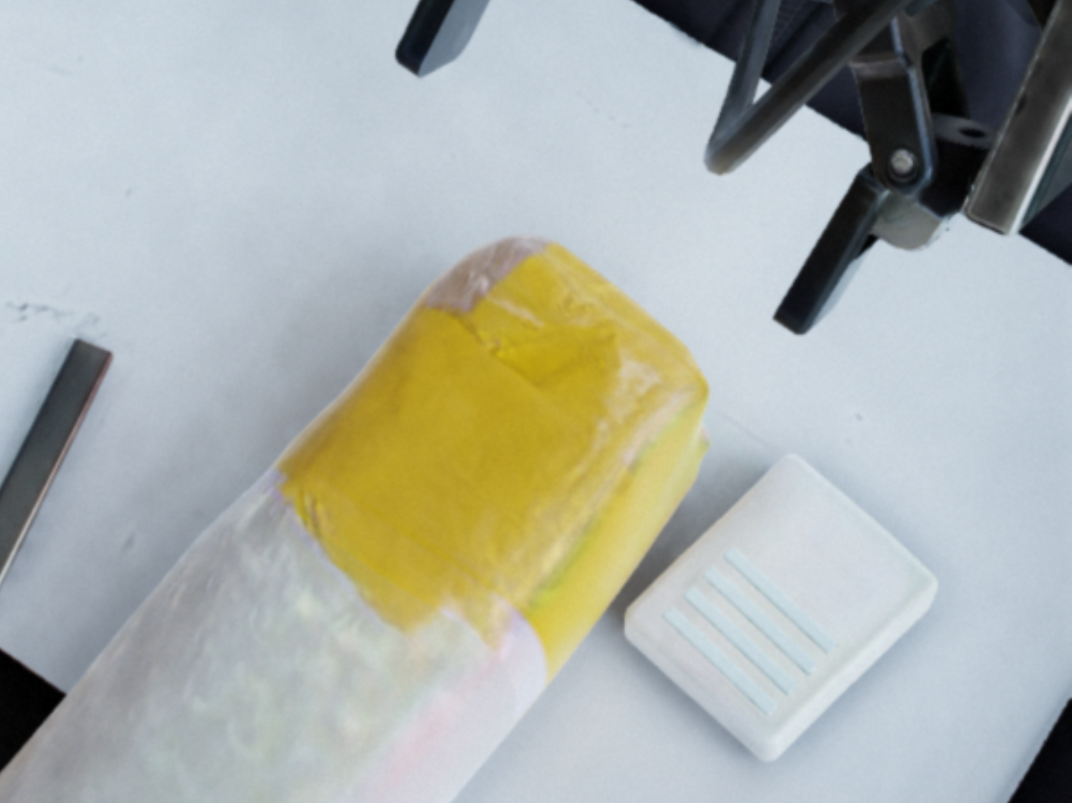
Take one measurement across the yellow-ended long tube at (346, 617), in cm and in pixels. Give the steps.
True span ≈ 7.1 cm
Endpoints: (224, 513), (497, 745)
Span in the image = √((497 - 224)² + (745 - 513)²) = 358 px
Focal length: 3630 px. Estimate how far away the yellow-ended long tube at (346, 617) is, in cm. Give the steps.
Distance from the camera = focal length × true span / span in the image = 3630 × 7.1 / 358 = 72.0 cm
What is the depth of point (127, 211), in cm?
80.6
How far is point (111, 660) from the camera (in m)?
0.715
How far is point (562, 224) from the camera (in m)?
0.800
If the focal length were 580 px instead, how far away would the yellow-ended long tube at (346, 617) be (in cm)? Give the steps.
Distance from the camera = focal length × true span / span in the image = 580 × 7.1 / 358 = 11.5 cm
